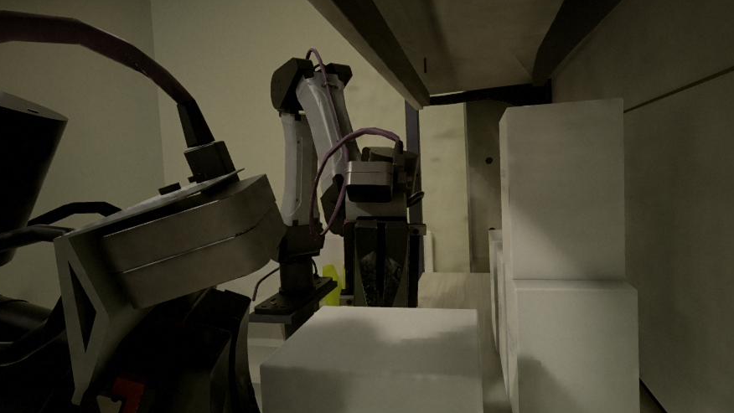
Question: Need to know if the white box at pixel (540,231) is further from the camera than the surface at (322,362). Yes or no?
Answer: Yes.

Question: The surface at (8,116): more than 30 cm from the lens or not? Yes or no?
Answer: No.

Question: The surface at (357,213) and the surface at (136,256): which of them is farther from the lens?
Answer: The surface at (357,213).

Question: the camera and the surface at (182,335) more than 9 cm apart? Yes or no?
Answer: Yes.

Question: Between the surface at (12,106) and the surface at (101,303), which is at greater depth?
Answer: The surface at (12,106).

Question: how far the surface at (357,213) from the white box at pixel (540,231)
Answer: Approx. 16.7 cm.

